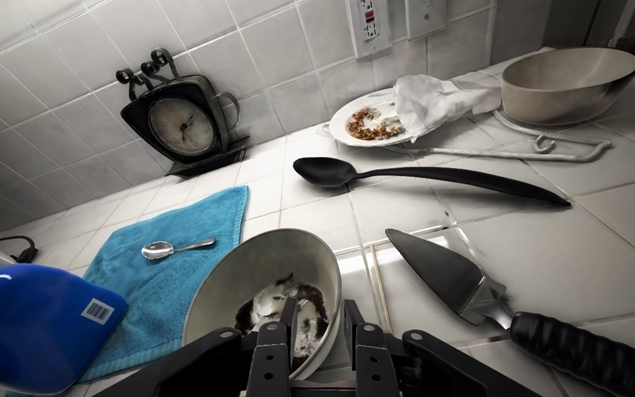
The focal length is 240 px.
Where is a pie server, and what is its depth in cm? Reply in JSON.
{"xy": [585, 356], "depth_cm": 15.1}
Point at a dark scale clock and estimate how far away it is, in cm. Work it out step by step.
Pixel: (162, 123)
Opposite edges: (144, 140), (214, 90)
Apparent size = sqrt((214 - 144)**2 + (140 - 90)**2) = 86 px
Real size ~ 18.5 cm
Distance from the camera = focal length * real size / apparent size = 240 * 18.5 / 86 = 51.6 cm
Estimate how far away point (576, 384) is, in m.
0.162
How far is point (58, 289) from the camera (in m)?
0.270
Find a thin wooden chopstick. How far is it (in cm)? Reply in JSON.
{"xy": [390, 325], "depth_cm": 21.8}
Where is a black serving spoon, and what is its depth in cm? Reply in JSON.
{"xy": [317, 175], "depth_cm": 40.8}
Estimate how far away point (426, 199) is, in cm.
31.3
